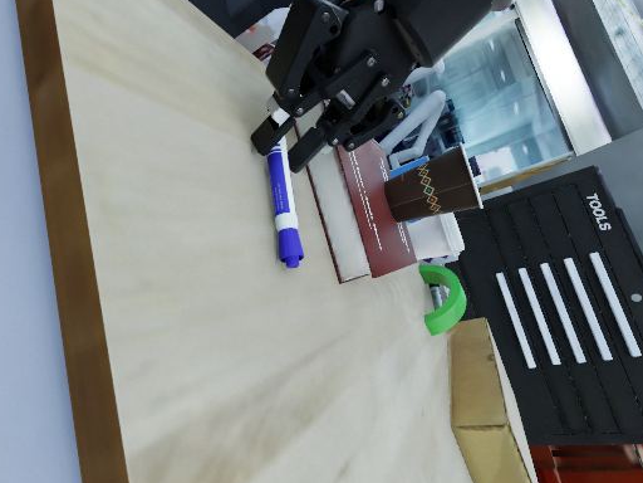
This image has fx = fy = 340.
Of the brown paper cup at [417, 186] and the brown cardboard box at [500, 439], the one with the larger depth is the brown cardboard box.
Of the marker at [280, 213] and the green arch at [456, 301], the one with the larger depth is the green arch.
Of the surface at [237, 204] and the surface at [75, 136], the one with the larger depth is the surface at [237, 204].
